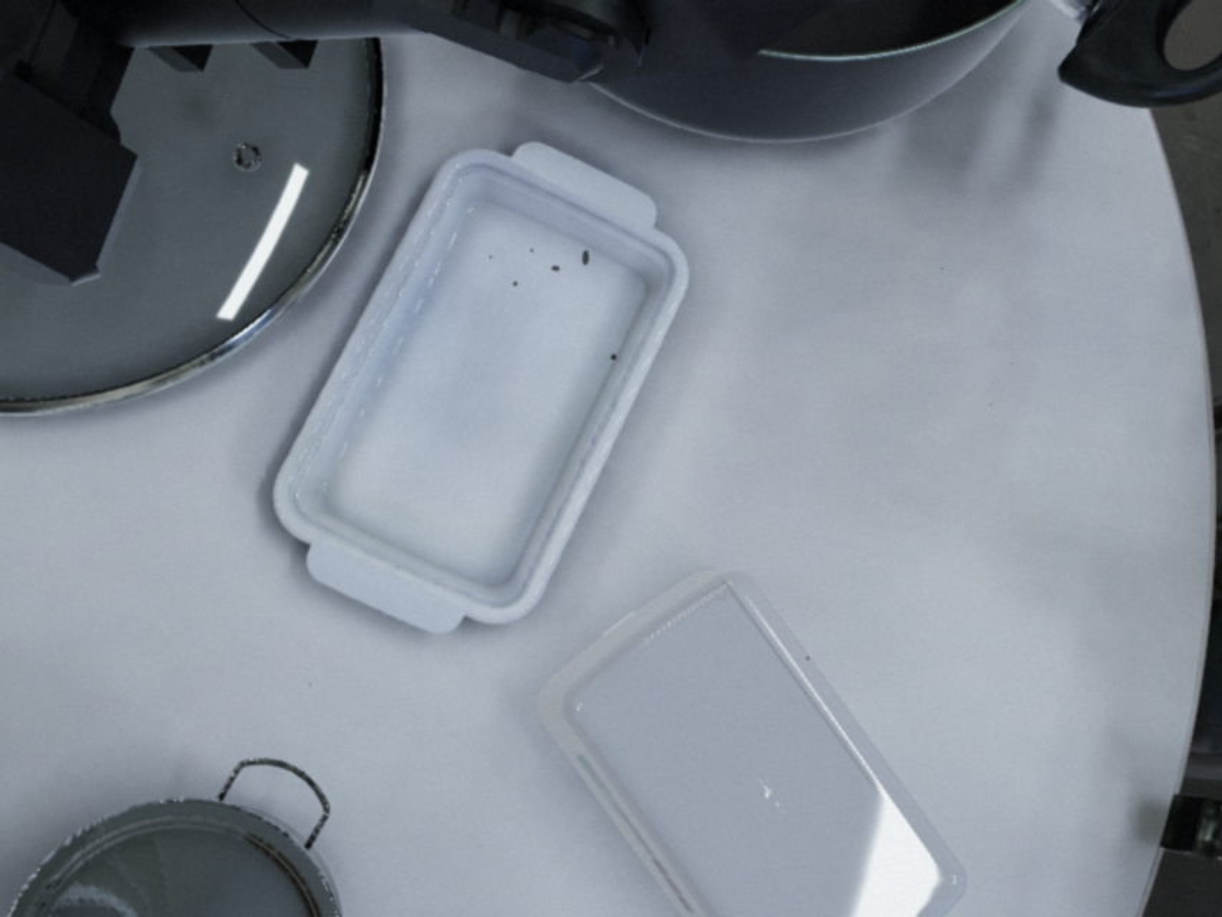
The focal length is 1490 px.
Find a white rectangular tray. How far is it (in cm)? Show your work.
Pixel: (490, 307)
Edge pixels: (373, 607), (593, 167)
Apparent size = √((593 − 373)² + (607 − 167)²) = 492 px
True size ≈ 17.9 cm
Distance = focal length × true size / apparent size = 1490 × 17.9 / 492 = 54.2 cm
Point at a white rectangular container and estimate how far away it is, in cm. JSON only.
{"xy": [787, 824], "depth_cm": 48.3}
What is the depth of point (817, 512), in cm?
57.0
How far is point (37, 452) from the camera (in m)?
0.523
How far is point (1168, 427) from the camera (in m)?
0.602
